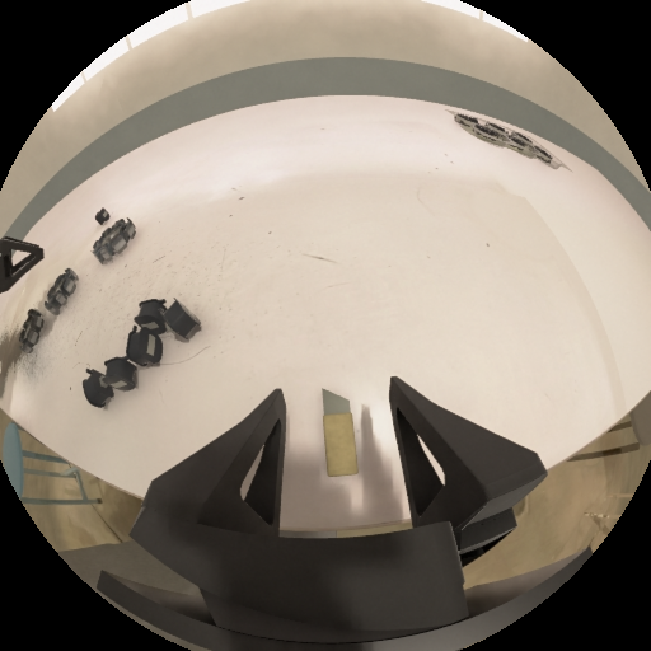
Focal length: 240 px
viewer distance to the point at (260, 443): 7.5 cm
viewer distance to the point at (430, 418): 6.4 cm
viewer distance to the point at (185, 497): 3.8 cm
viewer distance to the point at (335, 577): 2.6 cm
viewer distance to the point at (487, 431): 5.0 cm
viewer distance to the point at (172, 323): 17.0 cm
